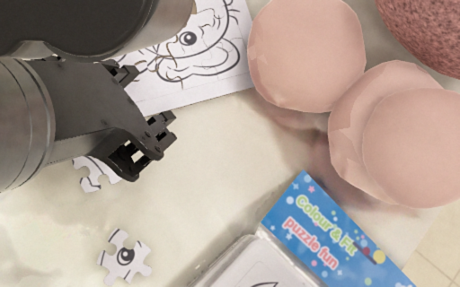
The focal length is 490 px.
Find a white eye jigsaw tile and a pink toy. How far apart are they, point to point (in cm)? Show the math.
White eye jigsaw tile: pixel (132, 258), depth ≈ 34.8 cm
Pink toy: pixel (398, 108), depth ≈ 31.1 cm
Difference in the image plane ≈ 20.3 cm
Depth difference = 34.8 - 31.1 = 3.7 cm
Straight-line distance = √(difference in the image plane² + depth difference²) = √(20.3² + 3.7²) = 20.6 cm
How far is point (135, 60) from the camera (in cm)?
36.9
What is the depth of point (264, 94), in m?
0.36
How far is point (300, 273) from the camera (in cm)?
35.4
